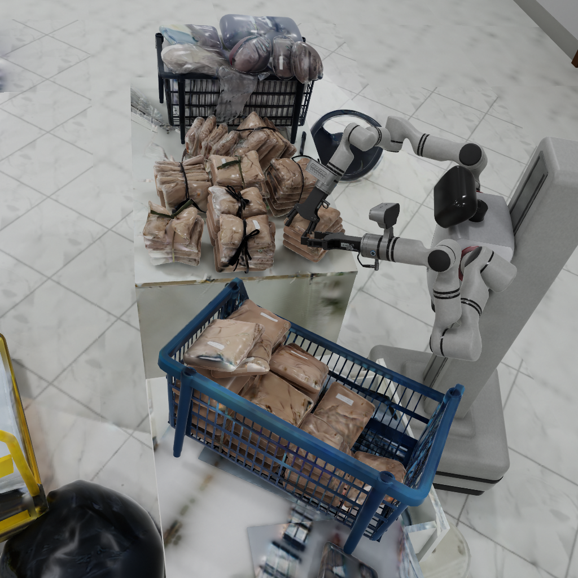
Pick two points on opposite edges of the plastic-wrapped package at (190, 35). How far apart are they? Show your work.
True size ~ 20.4 cm
Opposite edges: (161, 33), (218, 37)
Size in the image = sqrt((218 - 161)**2 + (37 - 33)**2) = 57 px
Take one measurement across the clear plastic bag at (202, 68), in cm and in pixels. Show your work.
True size ~ 30.6 cm
Opposite edges: (172, 45), (246, 101)
Size in the image = sqrt((246 - 172)**2 + (101 - 45)**2) = 93 px
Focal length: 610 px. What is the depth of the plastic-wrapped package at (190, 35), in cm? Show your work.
Distance from the camera = focal length * true size / size in the image = 610 * 20.4 / 57 = 218.3 cm
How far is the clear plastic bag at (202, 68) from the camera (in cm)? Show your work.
Distance from the camera = focal length * true size / size in the image = 610 * 30.6 / 93 = 200.7 cm
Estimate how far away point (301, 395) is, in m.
1.301
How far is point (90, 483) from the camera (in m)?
2.217
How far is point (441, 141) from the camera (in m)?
1.860
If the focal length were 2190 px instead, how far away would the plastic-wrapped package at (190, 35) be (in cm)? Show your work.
Distance from the camera = focal length * true size / size in the image = 2190 * 20.4 / 57 = 783.8 cm
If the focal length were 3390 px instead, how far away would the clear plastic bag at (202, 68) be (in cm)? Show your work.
Distance from the camera = focal length * true size / size in the image = 3390 * 30.6 / 93 = 1115.4 cm
